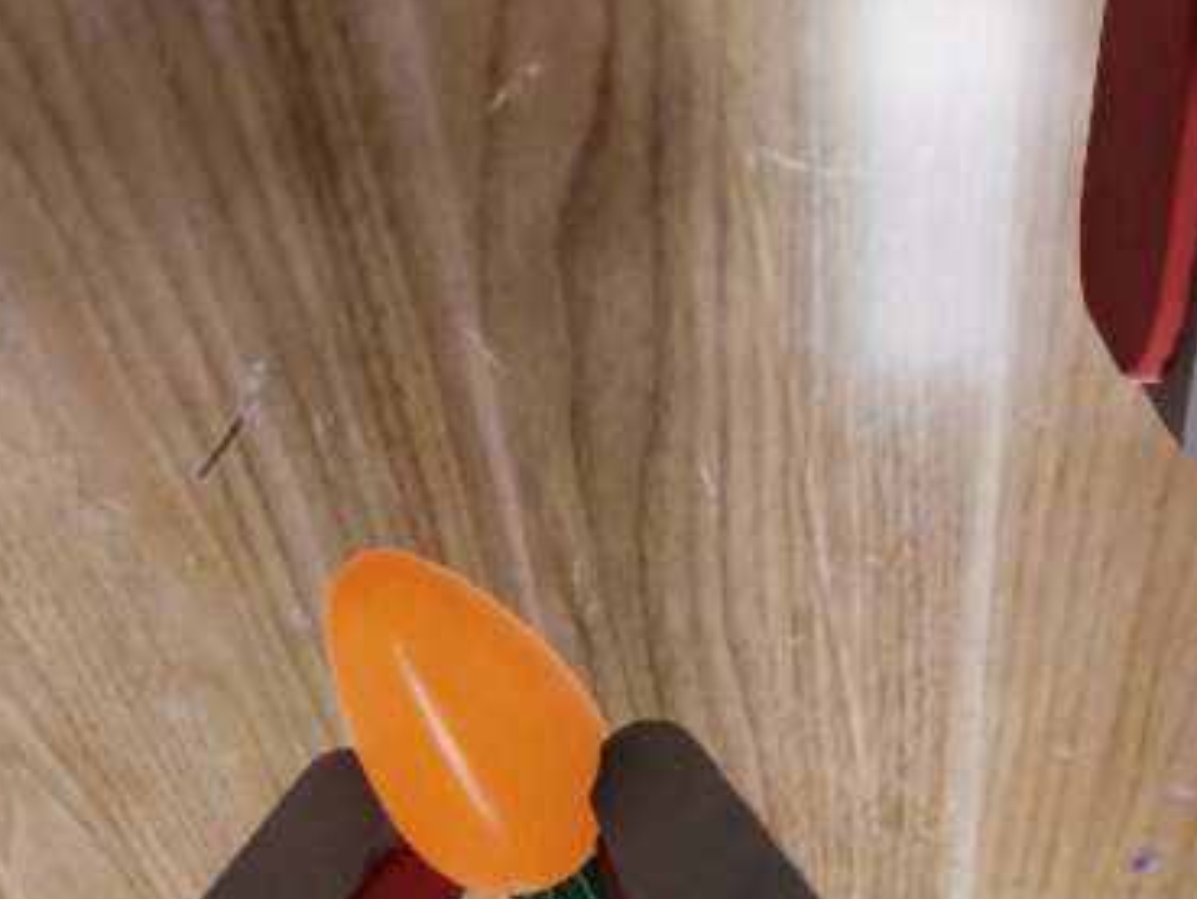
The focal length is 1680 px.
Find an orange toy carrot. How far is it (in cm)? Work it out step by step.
Position in the image: (517, 793)
Edges: (375, 791), (583, 687)
Apparent size = sqrt((583 - 375)**2 + (791 - 687)**2) = 233 px
Actual size ~ 3.5 cm
Depth = focal length * actual size / apparent size = 1680 * 3.5 / 233 = 25.2 cm
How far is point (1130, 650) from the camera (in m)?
0.407
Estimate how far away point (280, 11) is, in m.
0.301
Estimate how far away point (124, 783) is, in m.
0.466
